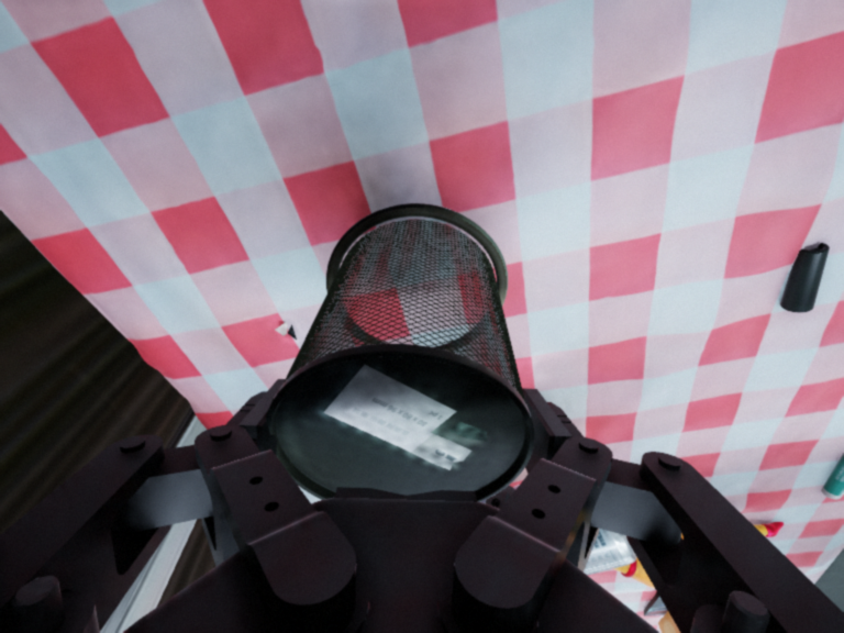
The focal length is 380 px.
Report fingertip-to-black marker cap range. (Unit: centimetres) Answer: 25.9 centimeters.
